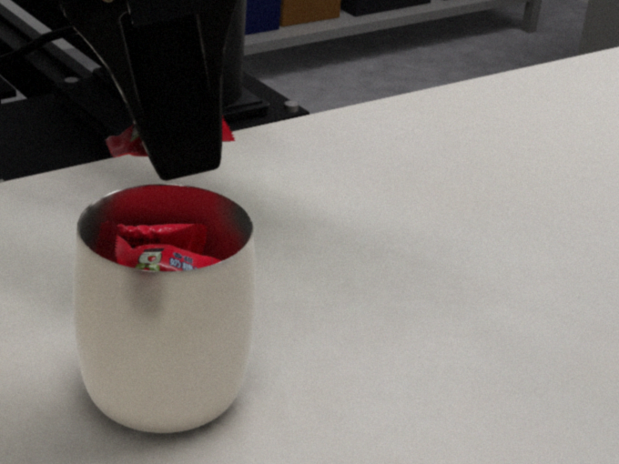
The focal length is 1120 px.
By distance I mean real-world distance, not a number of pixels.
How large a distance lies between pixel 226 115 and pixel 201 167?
300 millimetres

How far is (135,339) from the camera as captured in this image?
0.398 m

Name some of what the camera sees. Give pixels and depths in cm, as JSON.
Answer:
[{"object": "small steel cup", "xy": [134, 358], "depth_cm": 40.2}]

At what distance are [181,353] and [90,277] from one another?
42mm

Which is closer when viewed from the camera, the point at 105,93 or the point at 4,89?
the point at 105,93

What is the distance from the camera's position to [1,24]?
83.0cm

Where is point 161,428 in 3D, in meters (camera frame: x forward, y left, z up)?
(0.423, 0.056, -0.075)

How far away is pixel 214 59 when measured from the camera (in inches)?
13.92

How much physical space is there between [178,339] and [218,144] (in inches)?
2.89

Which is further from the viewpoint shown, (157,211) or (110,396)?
(157,211)

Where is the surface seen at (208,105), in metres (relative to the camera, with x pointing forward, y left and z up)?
(0.368, 0.033, 0.042)

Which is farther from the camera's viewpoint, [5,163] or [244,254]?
[5,163]

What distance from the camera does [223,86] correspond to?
671 mm

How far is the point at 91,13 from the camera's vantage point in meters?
0.327

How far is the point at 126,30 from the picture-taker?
35.0cm

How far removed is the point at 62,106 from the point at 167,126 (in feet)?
1.215

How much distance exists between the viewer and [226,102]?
678 mm

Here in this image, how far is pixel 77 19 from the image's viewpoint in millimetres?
329
